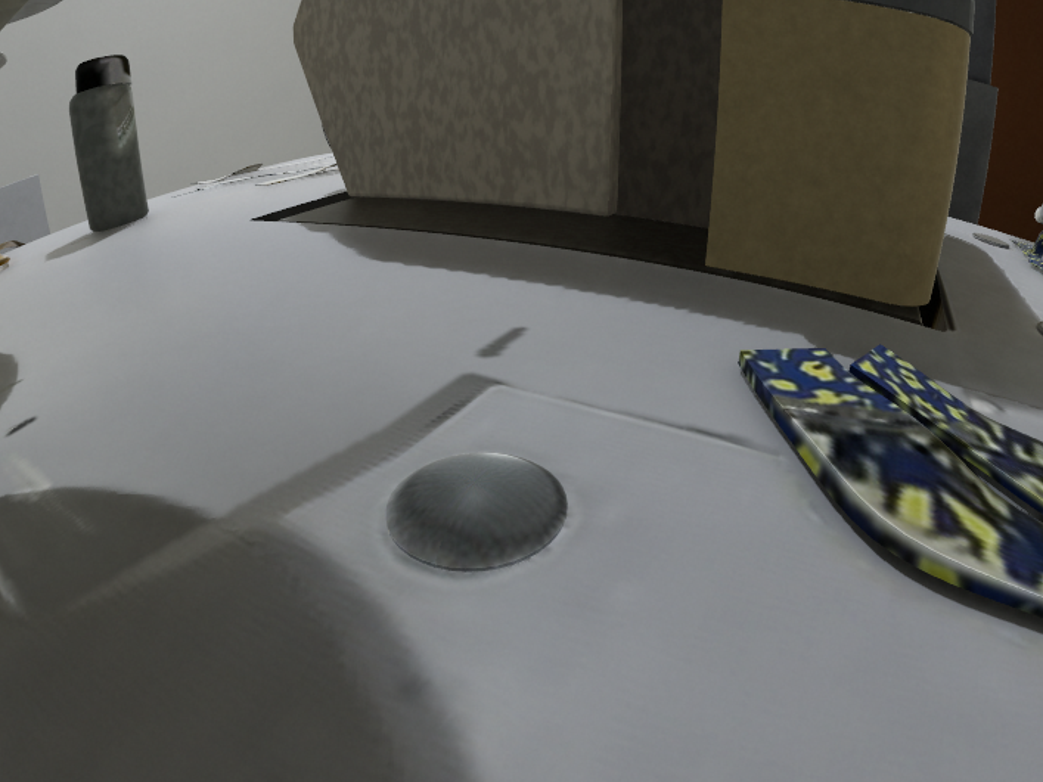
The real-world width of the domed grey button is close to 24 mm.
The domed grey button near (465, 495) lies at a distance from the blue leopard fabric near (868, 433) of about 63 mm.
